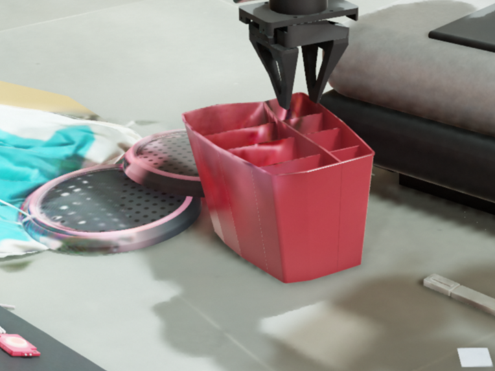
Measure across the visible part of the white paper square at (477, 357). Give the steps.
True size ≈ 2.8 cm
Endpoints: (459, 357), (490, 357)
Apparent size = 490 − 459 = 31 px
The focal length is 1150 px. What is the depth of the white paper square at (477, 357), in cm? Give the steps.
Depth = focal length × true size ÷ apparent size = 1150 × 2.8 ÷ 31 = 103.9 cm
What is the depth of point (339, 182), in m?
1.135
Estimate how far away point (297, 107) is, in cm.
130.2
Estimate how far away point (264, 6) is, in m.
1.118
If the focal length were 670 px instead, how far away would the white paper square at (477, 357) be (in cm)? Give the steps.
Depth = focal length × true size ÷ apparent size = 670 × 2.8 ÷ 31 = 60.5 cm
